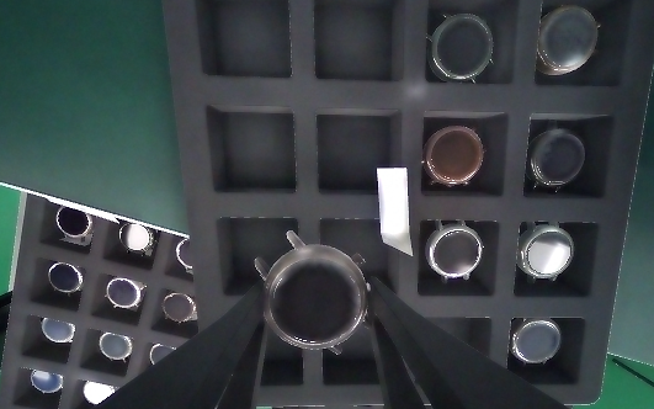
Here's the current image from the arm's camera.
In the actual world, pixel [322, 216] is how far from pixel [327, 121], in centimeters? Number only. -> 6.9
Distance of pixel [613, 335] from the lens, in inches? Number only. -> 9.6
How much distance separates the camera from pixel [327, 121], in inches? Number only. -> 7.5
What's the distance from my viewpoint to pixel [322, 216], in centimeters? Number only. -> 17.6
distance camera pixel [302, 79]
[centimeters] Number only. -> 16.2
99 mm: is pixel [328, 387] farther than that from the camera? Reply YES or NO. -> YES
